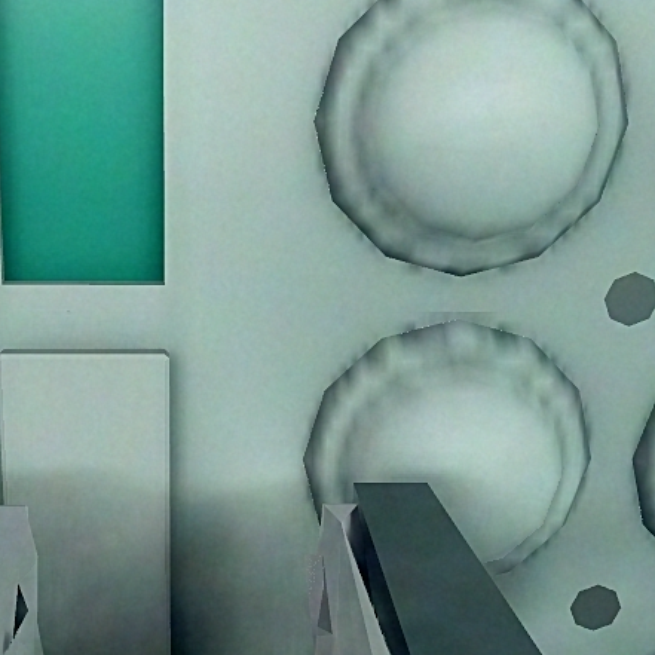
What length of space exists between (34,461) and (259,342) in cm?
1.7

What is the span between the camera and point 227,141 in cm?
7.4

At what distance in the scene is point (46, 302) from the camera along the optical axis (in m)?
0.07

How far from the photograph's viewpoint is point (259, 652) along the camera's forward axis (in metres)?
0.08

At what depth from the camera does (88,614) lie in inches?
3.14

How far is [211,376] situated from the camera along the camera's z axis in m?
0.08

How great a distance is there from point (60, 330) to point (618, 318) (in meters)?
0.04

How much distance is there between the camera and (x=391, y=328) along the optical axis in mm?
79

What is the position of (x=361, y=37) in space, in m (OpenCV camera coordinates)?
(0.002, -0.018, 0.072)

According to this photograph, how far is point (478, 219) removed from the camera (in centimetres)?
7.2

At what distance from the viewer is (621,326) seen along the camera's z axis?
81mm

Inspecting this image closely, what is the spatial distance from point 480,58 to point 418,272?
0.050 ft

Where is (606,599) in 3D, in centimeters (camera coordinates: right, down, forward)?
(2.0, 2.0, 8.6)

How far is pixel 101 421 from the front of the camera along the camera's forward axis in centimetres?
7.6

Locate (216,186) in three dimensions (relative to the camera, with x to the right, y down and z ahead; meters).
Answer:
(-0.007, -0.009, 0.075)
